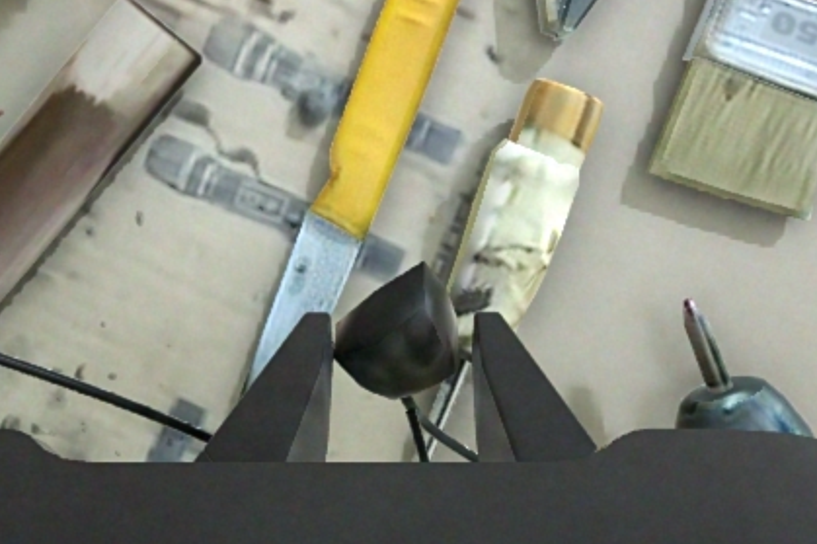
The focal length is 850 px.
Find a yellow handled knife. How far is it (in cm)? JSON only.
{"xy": [387, 59], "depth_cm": 28.1}
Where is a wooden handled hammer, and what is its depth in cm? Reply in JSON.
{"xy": [28, 194], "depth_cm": 27.1}
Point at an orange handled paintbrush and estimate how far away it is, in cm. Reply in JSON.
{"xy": [792, 0], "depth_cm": 27.8}
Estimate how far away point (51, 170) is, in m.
0.27
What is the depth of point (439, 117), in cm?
29.4
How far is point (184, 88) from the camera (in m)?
0.29
